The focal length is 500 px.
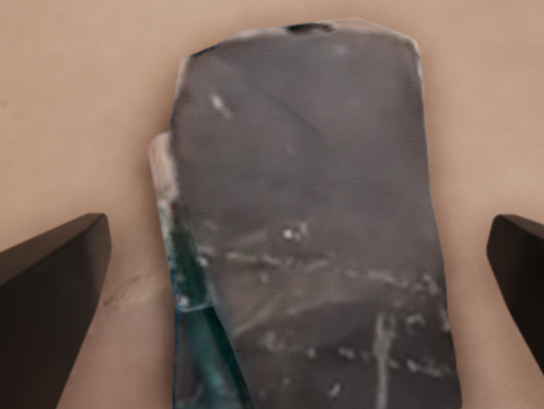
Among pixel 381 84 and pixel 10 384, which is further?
pixel 381 84

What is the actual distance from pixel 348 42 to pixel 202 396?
3.67 inches

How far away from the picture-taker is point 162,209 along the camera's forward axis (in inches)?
4.63

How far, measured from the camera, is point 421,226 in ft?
0.39

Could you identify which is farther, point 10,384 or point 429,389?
point 429,389

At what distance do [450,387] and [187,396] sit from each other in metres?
0.06

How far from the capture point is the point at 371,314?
0.11 m

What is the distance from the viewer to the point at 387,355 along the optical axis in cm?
11.0

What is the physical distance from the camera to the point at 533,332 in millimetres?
99

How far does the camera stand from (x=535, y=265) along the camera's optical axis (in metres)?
0.10

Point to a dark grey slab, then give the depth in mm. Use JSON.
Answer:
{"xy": [264, 273], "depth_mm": 111}

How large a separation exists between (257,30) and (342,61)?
0.02 metres

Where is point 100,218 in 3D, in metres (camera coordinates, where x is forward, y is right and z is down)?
(0.106, -0.037, 0.003)

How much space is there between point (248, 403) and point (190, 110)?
0.228 ft

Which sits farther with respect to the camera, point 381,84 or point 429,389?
point 381,84

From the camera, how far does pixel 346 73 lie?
12.8 centimetres

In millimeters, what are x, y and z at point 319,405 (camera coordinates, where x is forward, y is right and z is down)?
(105, 10, 42)

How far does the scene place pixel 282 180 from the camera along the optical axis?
12.0 cm
